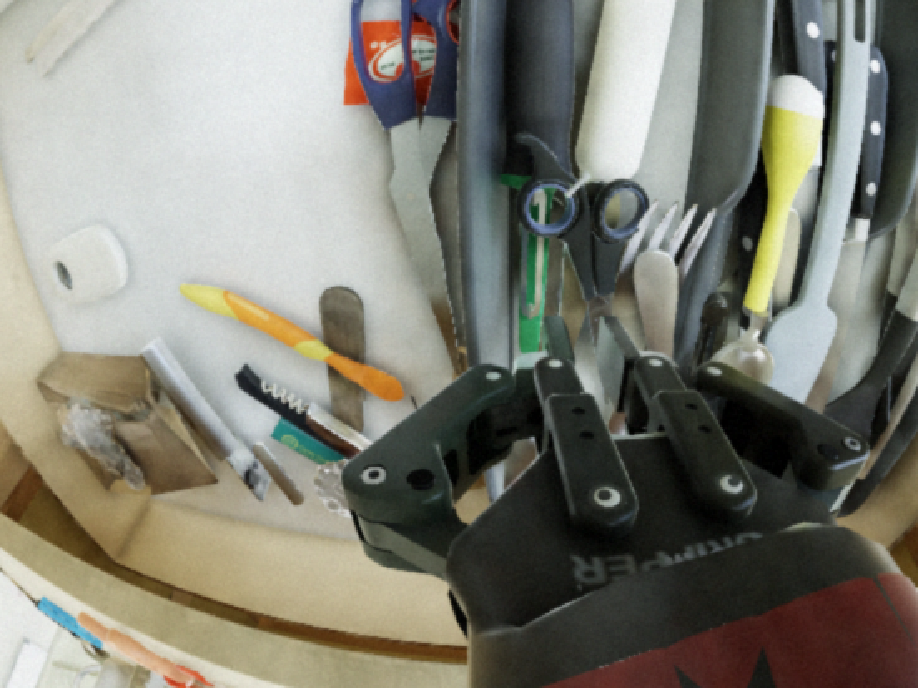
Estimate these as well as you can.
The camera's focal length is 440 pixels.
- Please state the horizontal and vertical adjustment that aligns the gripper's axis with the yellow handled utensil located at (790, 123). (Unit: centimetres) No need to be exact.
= 9 to the right; 9 up
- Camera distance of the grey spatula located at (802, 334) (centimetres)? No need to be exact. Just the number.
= 21
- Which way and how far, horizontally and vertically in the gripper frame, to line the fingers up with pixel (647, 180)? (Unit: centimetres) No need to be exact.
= 4 to the right; 6 up
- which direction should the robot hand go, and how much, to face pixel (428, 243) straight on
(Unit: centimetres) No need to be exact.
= 7 to the left; 3 up
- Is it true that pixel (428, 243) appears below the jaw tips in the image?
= no
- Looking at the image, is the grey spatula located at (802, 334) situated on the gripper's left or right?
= right
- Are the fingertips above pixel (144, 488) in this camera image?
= yes
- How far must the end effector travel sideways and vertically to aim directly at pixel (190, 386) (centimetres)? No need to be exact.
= 25 to the left; 6 down
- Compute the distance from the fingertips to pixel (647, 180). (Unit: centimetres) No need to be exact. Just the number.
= 9
